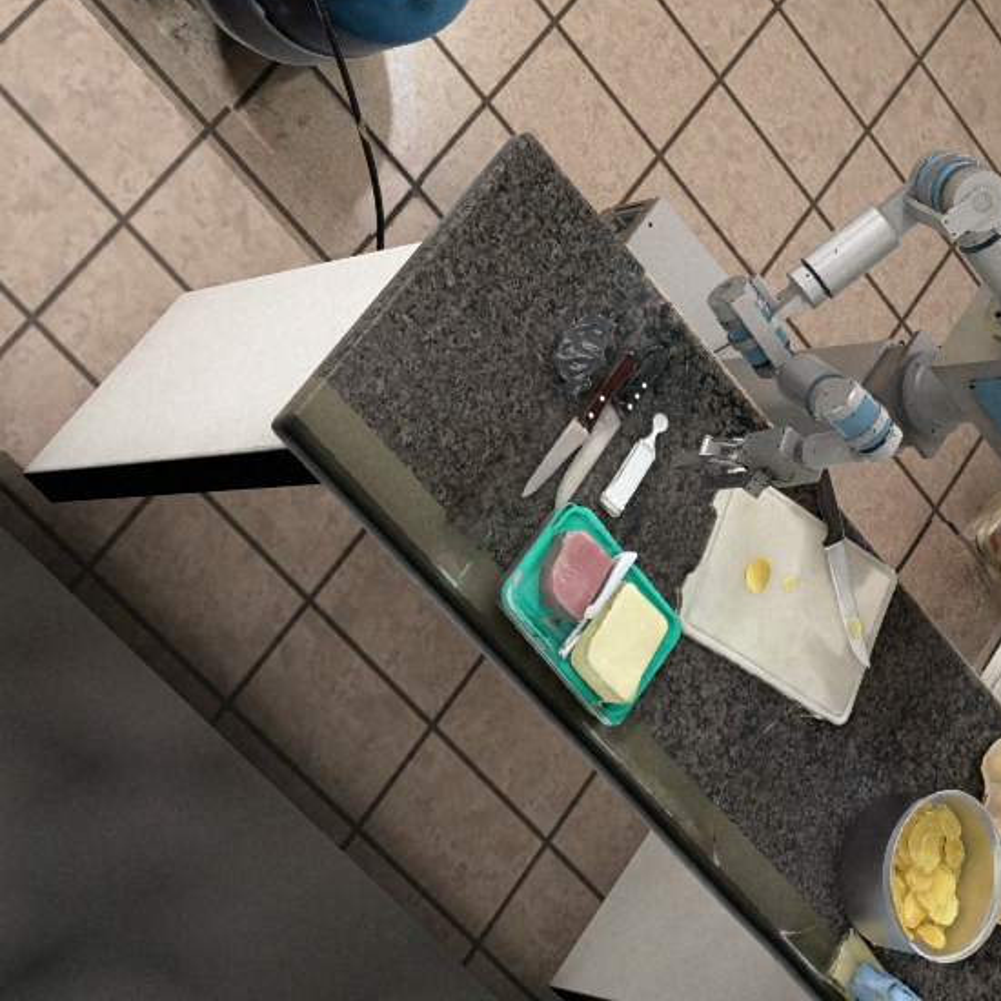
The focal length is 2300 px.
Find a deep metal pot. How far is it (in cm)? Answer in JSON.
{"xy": [969, 932], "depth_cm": 352.7}
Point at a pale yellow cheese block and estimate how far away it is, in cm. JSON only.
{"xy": [597, 661], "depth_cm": 311.4}
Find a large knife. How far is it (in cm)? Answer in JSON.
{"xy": [830, 539], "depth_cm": 348.0}
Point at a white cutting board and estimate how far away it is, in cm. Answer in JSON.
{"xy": [794, 637], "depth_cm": 344.6}
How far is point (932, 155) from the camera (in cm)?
319.4
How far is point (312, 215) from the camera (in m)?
4.010
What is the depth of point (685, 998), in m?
3.990
